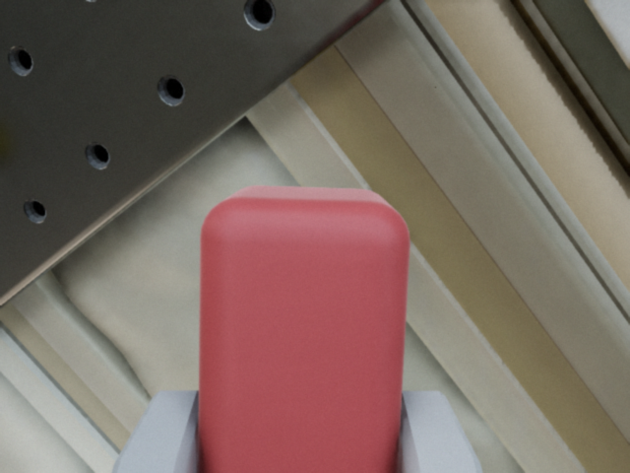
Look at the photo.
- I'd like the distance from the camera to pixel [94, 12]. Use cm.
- 13 cm
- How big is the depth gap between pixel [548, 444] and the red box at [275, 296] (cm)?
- 8 cm
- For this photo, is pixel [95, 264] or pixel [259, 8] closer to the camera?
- pixel [259, 8]
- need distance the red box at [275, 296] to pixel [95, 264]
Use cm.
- 12 cm
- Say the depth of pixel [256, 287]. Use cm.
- 8 cm
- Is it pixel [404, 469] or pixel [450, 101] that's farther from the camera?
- pixel [450, 101]
